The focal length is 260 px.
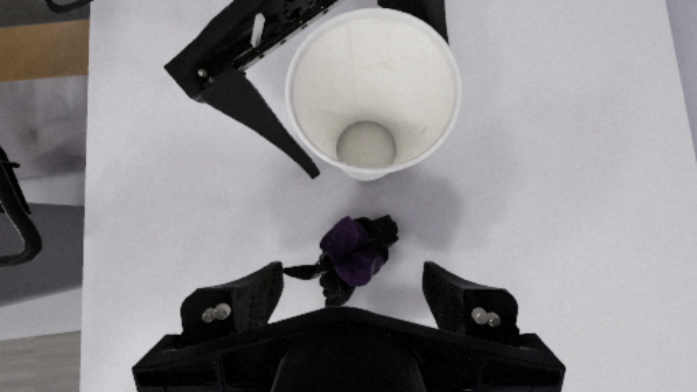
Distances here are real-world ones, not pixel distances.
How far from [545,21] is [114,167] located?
17.19 inches

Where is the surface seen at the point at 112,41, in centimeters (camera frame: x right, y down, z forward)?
(-23.0, -15.1, 26.6)

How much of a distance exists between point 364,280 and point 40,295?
626mm

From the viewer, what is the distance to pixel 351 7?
0.261 metres

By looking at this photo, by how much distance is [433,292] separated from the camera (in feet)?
0.531

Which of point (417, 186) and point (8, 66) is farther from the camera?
point (8, 66)

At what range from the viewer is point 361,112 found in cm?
22.7

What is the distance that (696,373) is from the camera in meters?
0.216

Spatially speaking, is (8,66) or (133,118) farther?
(8,66)

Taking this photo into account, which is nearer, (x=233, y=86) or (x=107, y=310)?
(x=233, y=86)

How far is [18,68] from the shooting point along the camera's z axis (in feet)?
3.539

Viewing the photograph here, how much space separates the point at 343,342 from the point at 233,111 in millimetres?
118

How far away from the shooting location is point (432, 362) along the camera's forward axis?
100 mm

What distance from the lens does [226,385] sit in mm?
100

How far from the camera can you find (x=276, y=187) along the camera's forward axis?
9.66 inches

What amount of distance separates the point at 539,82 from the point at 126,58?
40.0cm

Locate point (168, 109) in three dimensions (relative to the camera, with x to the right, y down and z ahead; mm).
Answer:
(-171, -82, 257)
